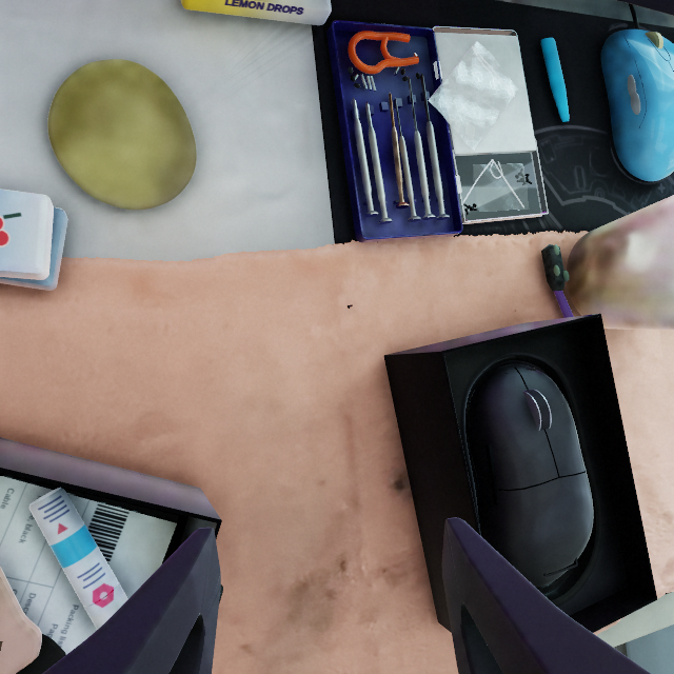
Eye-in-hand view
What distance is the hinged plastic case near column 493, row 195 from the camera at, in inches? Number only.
14.7
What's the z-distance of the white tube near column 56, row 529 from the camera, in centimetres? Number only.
23.8
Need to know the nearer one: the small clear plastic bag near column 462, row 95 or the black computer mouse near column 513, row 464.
black computer mouse
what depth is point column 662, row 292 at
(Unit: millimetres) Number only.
323
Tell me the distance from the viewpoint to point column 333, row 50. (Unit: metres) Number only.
0.336
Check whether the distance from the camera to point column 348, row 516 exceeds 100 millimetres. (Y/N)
Y
